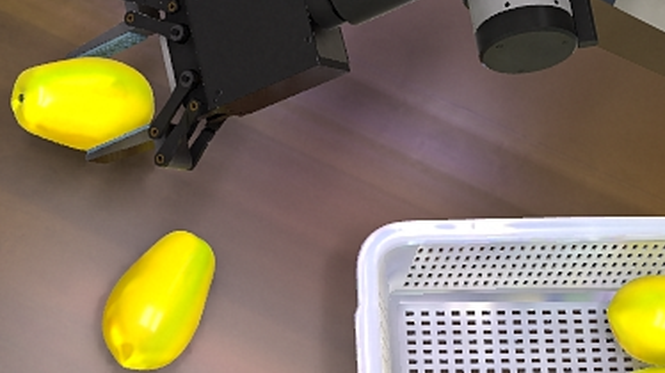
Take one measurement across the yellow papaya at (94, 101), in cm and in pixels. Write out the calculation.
Actual span ≈ 10.5 cm
Opposite edges: (14, 115), (152, 92)
Span in pixels = √((152 − 14)² + (115 − 92)²) = 140 px
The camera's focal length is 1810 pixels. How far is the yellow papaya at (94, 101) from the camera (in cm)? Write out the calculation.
Depth = focal length × actual span / span in pixels = 1810 × 10.5 / 140 = 135.8 cm
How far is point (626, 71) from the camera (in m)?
1.467
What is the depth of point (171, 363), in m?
1.373
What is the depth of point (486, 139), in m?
1.443
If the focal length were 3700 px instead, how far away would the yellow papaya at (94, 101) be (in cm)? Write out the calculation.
Depth = focal length × actual span / span in pixels = 3700 × 10.5 / 140 = 277.5 cm
